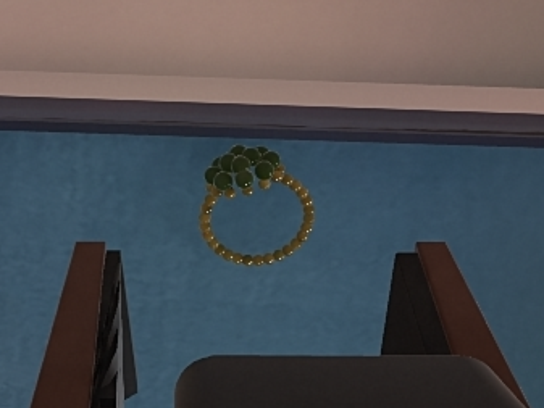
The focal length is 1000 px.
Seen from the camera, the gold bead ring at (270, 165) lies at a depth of 0.18 metres.
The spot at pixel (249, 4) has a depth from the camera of 0.17 metres.
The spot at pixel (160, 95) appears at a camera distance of 0.16 metres.
